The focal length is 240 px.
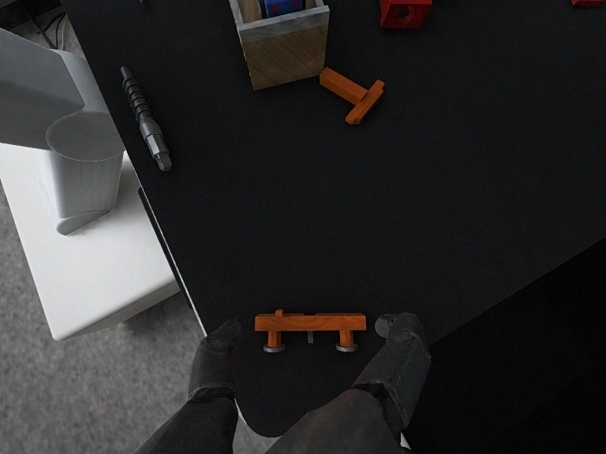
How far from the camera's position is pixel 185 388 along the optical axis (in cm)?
80.8

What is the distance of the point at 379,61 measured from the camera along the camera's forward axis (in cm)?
26.2

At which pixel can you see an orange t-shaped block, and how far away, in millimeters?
(355,94), 236 millimeters

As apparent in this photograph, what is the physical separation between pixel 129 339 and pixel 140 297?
333 mm

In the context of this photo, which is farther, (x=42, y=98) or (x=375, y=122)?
(x=42, y=98)

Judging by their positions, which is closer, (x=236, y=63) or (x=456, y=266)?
(x=456, y=266)

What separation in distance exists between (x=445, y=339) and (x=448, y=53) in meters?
0.878

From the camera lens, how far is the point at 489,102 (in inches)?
9.98

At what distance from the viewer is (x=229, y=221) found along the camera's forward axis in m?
0.228

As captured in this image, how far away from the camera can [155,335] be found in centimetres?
83.8

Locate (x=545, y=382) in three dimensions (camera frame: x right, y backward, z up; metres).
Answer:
(0.816, -0.808, -0.524)

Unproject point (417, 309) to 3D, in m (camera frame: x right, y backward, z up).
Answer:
(0.101, -0.214, -0.073)

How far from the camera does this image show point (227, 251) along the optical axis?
22.3 centimetres

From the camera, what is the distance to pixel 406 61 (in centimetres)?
26.3

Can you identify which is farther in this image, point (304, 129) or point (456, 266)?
point (304, 129)

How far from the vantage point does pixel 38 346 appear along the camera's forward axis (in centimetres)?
83.0

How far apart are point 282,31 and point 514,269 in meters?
0.294

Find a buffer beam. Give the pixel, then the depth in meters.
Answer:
(351, 323), 0.195 meters

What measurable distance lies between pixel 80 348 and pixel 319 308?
1.055m

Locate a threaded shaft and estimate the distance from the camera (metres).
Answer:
(149, 135), 0.227 metres
